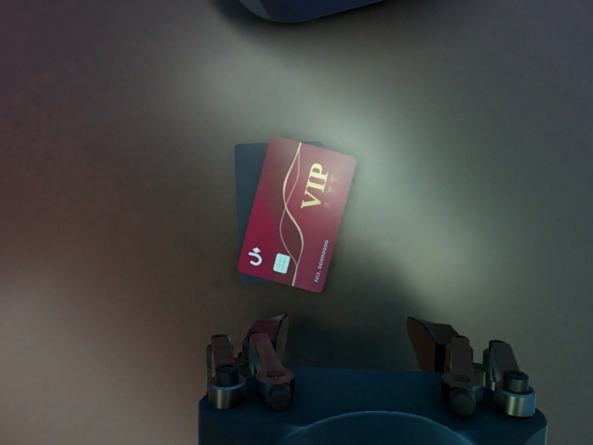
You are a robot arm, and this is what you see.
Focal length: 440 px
the dark card at (x=249, y=182) distance from viewpoint: 26.7 cm
viewer distance to the surface at (x=570, y=161): 25.5 cm
farther item, the red vip card at (x=306, y=188) vs the surface at (x=294, y=429): the red vip card at (x=306, y=188)
depth at the surface at (x=368, y=402): 11.9 cm
